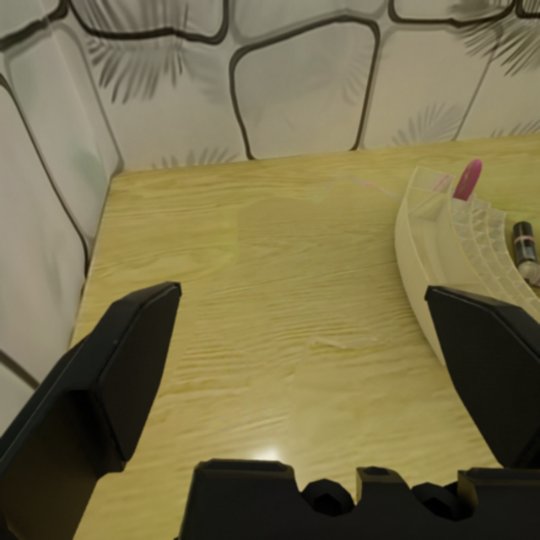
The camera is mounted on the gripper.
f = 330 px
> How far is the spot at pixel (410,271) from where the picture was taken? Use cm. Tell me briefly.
I'd estimate 32.7 cm.
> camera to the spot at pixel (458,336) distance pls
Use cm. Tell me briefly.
Approximately 9.1 cm.
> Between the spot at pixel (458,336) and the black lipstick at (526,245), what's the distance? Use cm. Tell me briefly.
Around 36.4 cm, point to point.
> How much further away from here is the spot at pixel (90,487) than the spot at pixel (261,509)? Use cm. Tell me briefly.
It's 4.1 cm deeper.
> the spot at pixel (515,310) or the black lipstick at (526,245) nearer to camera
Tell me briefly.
The spot at pixel (515,310), by the look of it.
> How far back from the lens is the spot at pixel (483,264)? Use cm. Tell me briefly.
It's about 33.3 cm away.
